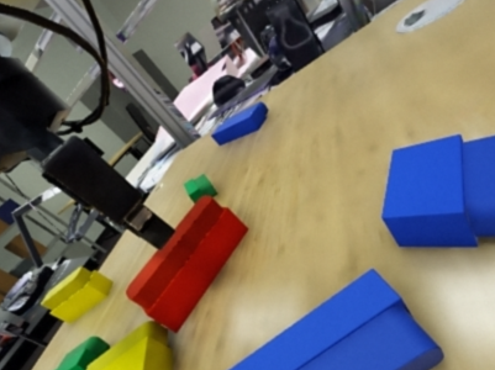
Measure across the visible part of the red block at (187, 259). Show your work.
Real size: about 12.4 cm
Endpoints: (148, 316), (224, 207)
Size in pixels = sqrt((224 - 148)^2 + (316 - 207)^2) = 133 px
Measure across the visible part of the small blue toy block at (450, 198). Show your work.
Real size: about 6.8 cm
Endpoints: (438, 139), (461, 247)
Size in pixels = sqrt((461 - 438)^2 + (247 - 139)^2) = 110 px
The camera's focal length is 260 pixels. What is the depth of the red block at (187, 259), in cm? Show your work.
Distance from the camera = focal length * real size / size in pixels = 260 * 12.4 / 133 = 24.2 cm
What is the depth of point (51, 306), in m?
0.420
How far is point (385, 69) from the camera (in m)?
0.346
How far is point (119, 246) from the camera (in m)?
0.568
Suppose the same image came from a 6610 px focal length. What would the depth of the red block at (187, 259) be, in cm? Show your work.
Distance from the camera = focal length * real size / size in pixels = 6610 * 12.4 / 133 = 616.3 cm
